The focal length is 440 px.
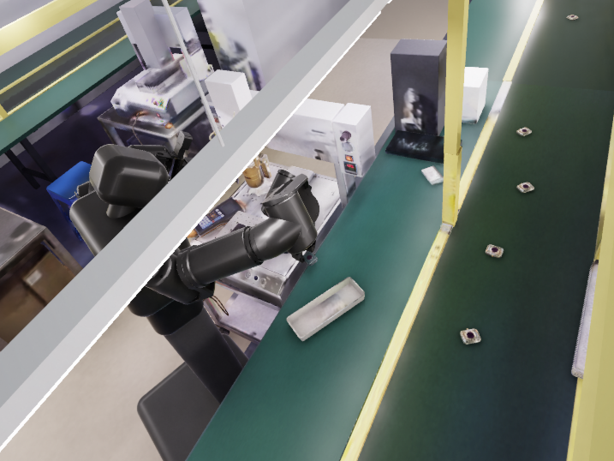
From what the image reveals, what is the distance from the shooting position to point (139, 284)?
21.50 inches

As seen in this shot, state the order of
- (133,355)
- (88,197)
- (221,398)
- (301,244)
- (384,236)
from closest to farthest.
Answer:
(301,244) → (88,197) → (384,236) → (221,398) → (133,355)

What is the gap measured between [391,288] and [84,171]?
6.937ft

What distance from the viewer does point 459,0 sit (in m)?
0.912

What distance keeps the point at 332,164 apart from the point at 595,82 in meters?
1.513

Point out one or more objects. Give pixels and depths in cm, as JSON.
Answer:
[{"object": "dark green conveyor belt", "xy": [514, 432], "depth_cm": 103.0}, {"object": "white open box", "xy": [313, 309], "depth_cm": 132.5}]

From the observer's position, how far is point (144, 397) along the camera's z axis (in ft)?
5.835

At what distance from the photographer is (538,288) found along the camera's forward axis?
4.087ft

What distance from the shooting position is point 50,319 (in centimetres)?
49.4

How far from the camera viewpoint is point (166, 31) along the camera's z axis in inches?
93.38

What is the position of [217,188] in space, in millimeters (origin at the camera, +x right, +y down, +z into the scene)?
(-130, -61, 630)

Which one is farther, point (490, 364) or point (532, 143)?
point (532, 143)

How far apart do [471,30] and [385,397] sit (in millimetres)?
1992

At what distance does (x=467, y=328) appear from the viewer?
1.200m

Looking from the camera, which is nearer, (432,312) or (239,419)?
(239,419)

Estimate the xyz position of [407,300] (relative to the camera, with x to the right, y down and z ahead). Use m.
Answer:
(0.288, 0.199, 1.292)

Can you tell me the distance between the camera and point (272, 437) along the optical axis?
3.651 feet

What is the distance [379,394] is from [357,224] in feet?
1.915
